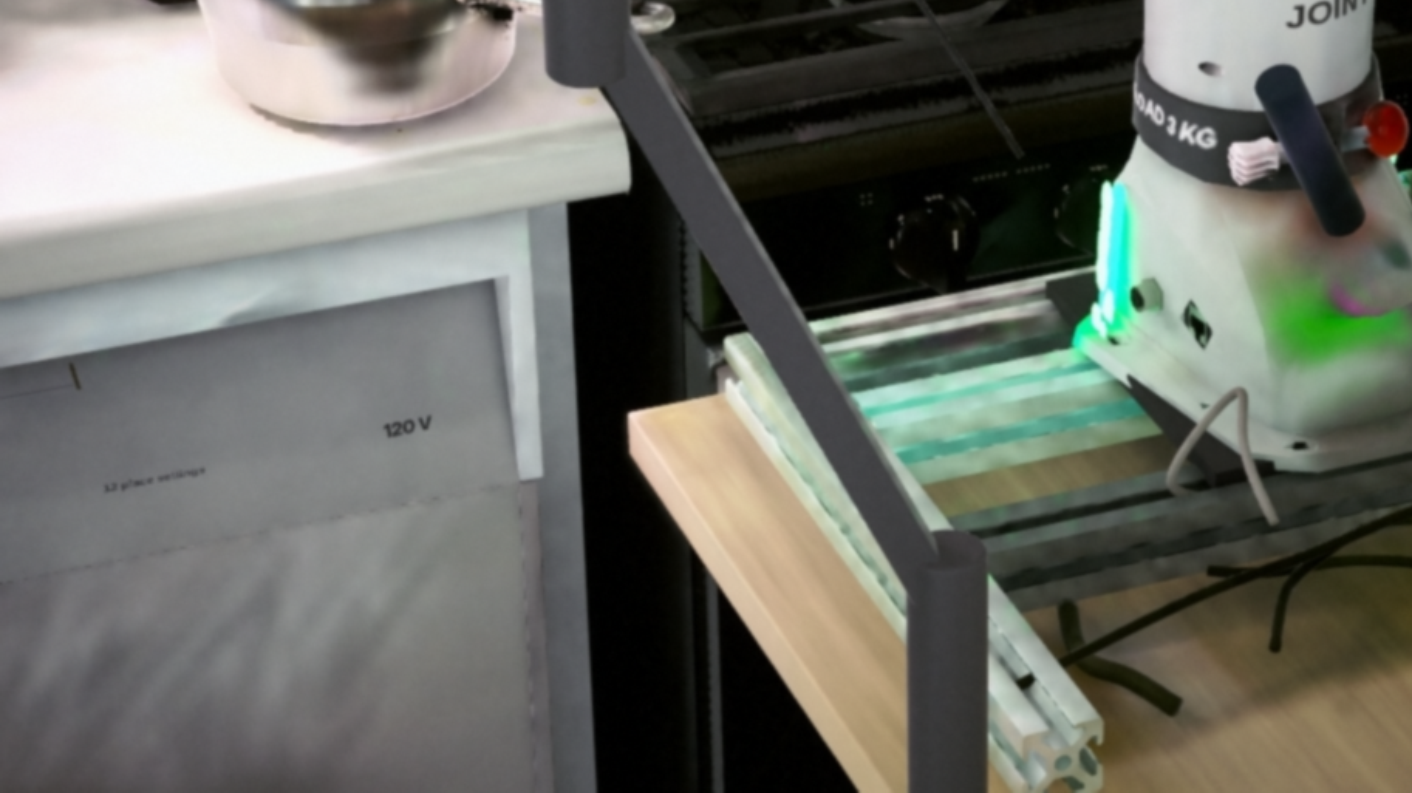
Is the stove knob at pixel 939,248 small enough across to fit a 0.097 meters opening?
yes
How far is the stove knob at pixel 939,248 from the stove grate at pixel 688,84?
0.16 meters
